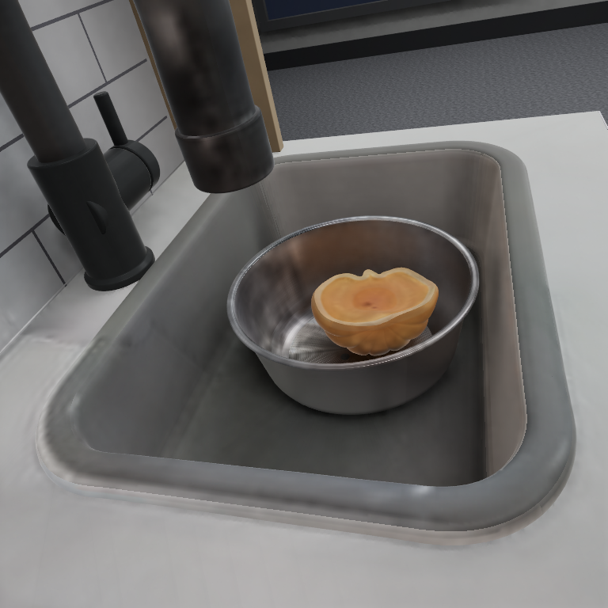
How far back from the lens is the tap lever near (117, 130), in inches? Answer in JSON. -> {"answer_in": 10.2}
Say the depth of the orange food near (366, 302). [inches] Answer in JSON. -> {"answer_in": 9.9}
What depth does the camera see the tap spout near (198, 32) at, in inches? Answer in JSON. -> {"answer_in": 4.6}
